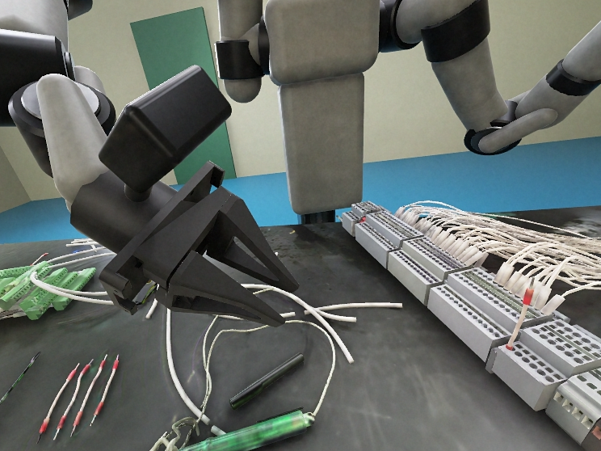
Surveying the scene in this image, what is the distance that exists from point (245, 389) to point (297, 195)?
0.435 meters

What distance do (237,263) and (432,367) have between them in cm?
19.7

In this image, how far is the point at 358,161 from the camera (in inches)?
23.15

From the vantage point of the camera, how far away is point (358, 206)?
0.459 meters

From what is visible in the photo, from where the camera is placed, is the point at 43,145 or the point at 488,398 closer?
the point at 43,145

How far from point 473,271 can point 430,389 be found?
0.122 metres

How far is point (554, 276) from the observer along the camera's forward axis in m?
0.230

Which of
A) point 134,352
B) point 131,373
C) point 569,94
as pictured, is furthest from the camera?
point 569,94

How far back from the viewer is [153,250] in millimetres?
127

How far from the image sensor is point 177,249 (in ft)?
0.438

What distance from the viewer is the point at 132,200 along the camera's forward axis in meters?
0.138

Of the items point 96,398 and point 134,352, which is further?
point 134,352

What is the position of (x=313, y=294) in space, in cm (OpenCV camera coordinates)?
(1.4, 9.0, 33.9)

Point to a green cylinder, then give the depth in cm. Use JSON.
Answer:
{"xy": [290, 425], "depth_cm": 19.2}

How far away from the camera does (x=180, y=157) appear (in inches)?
3.27

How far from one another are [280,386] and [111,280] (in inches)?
7.15

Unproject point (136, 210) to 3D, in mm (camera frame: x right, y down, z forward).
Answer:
(-96, -8, 139)

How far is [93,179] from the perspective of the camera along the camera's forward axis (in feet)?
0.444

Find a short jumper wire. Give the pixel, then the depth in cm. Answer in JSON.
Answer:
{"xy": [527, 292], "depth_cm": 19.5}
